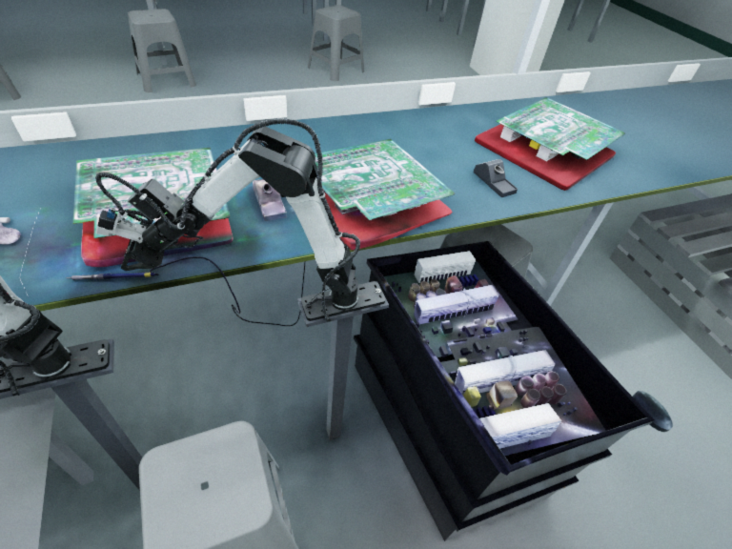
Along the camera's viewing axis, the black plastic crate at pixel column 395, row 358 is 139 centimetres out.
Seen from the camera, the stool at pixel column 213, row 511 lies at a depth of 103 centimetres.
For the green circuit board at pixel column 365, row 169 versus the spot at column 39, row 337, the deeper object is the green circuit board at pixel column 365, row 169.
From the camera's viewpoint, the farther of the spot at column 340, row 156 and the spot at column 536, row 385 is the spot at column 340, row 156.
